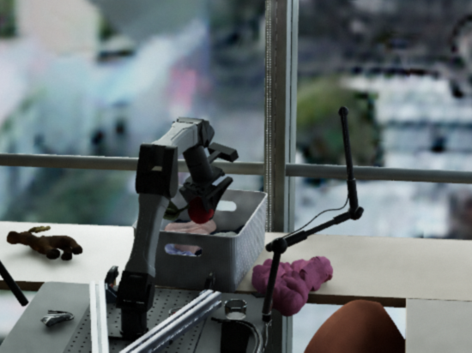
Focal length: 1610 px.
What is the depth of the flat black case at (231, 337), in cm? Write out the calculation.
Real size ~ 6.7 cm
Edges: (220, 337), (248, 337)
Apparent size = 248 - 220 = 28 px
Distance = focal length * real size / apparent size = 1610 * 6.7 / 28 = 385.2 cm
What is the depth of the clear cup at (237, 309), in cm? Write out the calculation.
Real size ~ 5.3 cm
Edges: (224, 309), (246, 309)
Apparent size = 246 - 224 = 22 px
Distance = focal length * real size / apparent size = 1610 * 5.3 / 22 = 387.9 cm
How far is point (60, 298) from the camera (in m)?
4.123
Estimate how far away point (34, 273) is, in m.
4.319
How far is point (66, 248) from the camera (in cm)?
444.9
